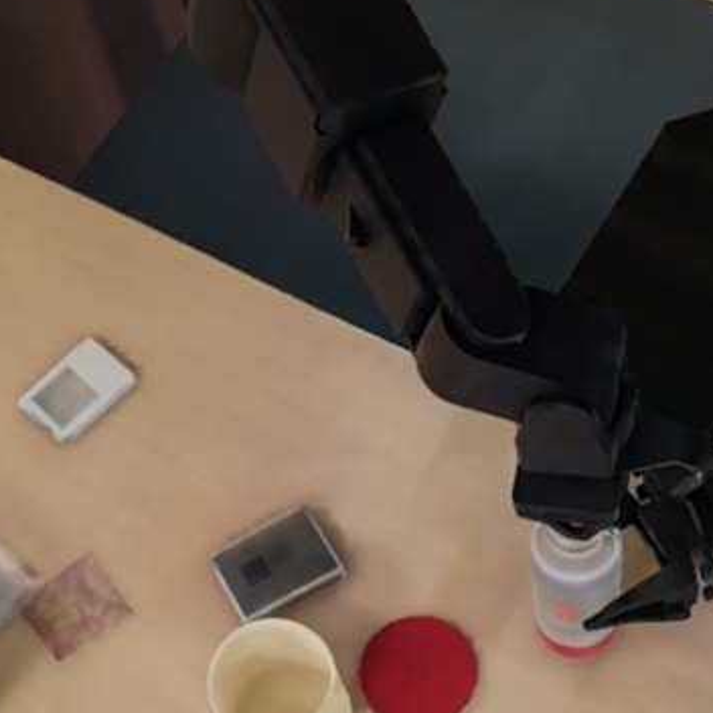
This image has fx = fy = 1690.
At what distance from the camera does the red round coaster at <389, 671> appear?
roughly 4.3 ft

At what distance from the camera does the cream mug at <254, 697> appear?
roughly 4.3 ft

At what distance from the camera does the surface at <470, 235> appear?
roughly 3.2 ft

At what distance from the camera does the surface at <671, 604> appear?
roughly 4.1 ft

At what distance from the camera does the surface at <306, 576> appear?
roughly 4.4 ft

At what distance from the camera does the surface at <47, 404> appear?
roughly 4.8 ft

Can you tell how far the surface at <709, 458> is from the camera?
roughly 3.4 ft

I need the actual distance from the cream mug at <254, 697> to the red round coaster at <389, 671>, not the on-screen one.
roughly 0.4 ft

